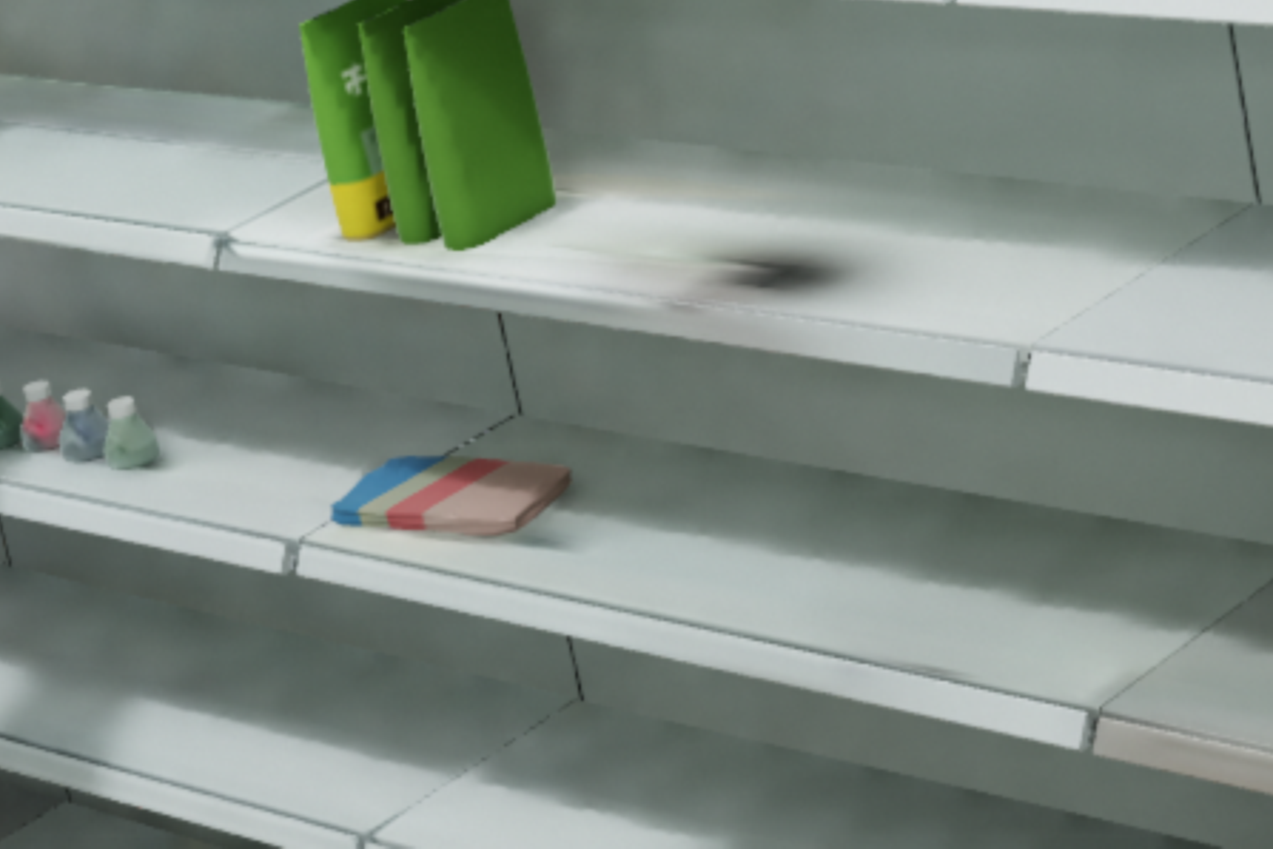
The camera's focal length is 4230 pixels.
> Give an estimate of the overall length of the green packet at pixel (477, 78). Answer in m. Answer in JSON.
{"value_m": 0.20}
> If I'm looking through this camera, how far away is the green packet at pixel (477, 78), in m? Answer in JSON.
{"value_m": 3.58}
